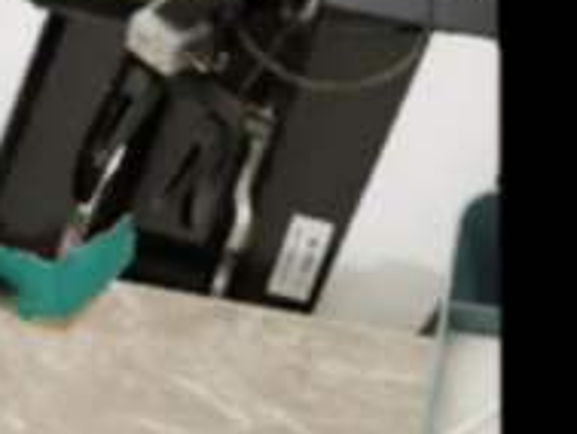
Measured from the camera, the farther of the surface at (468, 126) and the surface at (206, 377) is the surface at (468, 126).
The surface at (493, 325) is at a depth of 3.95m.
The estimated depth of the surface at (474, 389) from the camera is 3.94m.
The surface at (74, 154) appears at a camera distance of 5.01m.
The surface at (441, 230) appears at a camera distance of 4.90m.
